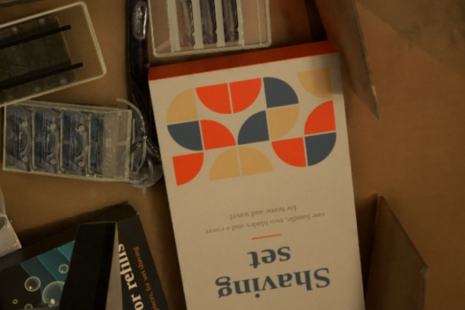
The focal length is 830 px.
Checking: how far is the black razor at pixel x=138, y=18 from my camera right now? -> 0.497 metres.
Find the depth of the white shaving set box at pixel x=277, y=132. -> 0.485 metres.
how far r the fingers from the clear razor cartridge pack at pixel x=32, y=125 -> 0.353 metres.
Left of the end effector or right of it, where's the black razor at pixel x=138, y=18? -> Left.
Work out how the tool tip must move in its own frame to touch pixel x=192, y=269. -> Left 0.018 metres, down 0.167 metres, forward 0.302 metres.
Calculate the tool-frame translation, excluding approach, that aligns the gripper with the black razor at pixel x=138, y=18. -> Left 0.050 metres, down 0.018 metres.
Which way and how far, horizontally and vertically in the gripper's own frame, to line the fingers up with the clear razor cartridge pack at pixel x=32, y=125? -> Left 0.114 metres, down 0.081 metres.
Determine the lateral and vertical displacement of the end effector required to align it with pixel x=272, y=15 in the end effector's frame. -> Right 0.033 metres, down 0.019 metres.
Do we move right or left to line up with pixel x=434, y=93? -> Right.
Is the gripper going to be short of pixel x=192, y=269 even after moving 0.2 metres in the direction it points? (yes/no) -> Yes.
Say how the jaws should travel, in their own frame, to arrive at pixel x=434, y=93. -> Right 0.133 metres, down 0.066 metres, forward 0.339 metres.
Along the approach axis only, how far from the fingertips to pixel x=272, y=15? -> 0.352 metres.
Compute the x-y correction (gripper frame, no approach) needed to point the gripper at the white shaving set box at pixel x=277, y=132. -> Right 0.031 metres, down 0.080 metres.
